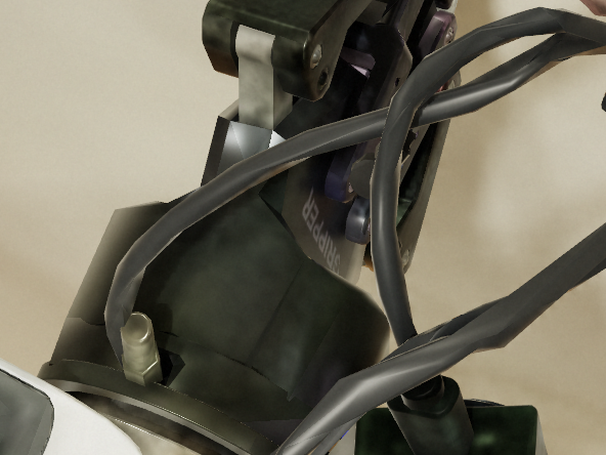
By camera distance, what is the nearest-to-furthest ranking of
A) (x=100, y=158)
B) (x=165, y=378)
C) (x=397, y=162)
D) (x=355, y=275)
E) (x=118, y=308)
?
(x=397, y=162), (x=118, y=308), (x=165, y=378), (x=355, y=275), (x=100, y=158)

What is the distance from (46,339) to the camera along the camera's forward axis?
4.564 feet

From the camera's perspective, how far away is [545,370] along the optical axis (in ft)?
3.625

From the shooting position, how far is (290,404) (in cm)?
55.9

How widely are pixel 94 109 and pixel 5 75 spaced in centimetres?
4.1

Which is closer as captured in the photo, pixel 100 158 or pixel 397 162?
pixel 397 162

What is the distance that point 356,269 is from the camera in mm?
631

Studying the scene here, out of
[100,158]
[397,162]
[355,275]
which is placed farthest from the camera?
[100,158]

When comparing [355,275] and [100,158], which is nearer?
[355,275]

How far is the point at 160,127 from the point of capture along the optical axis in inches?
40.17

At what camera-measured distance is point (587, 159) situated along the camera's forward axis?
0.880 meters

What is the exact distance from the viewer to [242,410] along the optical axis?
55.1 centimetres

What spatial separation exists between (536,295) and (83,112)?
0.596 meters

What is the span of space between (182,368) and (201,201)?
0.072 m

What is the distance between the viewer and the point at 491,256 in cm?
100.4

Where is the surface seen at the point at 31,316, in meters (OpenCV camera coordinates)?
(-0.151, 0.049, 1.359)

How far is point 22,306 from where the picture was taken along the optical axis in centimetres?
135.0

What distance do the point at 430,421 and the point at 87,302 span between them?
0.131 m

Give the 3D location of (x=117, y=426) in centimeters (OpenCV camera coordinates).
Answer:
(-4.1, 4.4, 53.7)

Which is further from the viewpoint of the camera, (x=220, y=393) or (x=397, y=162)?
(x=220, y=393)

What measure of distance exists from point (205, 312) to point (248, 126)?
45 mm

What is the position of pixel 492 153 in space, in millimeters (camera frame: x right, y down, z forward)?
(71, -28, 909)

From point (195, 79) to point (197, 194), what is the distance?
0.470m
